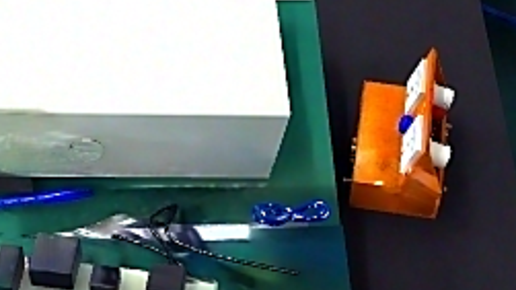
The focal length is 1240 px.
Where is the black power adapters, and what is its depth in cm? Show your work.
Pixel: (52, 254)
Edge pixels: (51, 287), (59, 234)
Size in the image = √((59 - 51)² + (287 - 234)²) = 54 px
Actual size ≈ 6.6 cm
Distance = focal length × actual size / size in the image = 1240 × 6.6 / 54 = 151.6 cm
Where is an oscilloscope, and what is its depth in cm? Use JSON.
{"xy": [190, 66], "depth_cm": 164.2}
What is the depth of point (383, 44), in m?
2.12
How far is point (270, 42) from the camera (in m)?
1.69
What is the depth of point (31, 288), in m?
1.55
